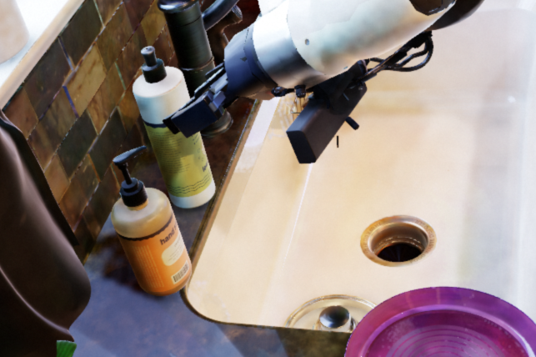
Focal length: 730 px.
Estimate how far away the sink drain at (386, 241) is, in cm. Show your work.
True size ≈ 11.5 cm
Opposite edges: (360, 241), (436, 241)
Size in pixels = 436 - 360 = 76 px
Depth = focal length × true size / size in pixels = 730 × 11.5 / 76 = 110.5 cm
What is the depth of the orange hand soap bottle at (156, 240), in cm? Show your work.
True size ≈ 6.5 cm
Opposite edges: (125, 254), (179, 232)
Size in pixels = √((179 - 125)² + (254 - 232)²) = 58 px
Depth = focal length × true size / size in pixels = 730 × 6.5 / 58 = 81.8 cm
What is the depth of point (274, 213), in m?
1.16
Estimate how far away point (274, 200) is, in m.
1.16
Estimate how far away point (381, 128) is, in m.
1.32
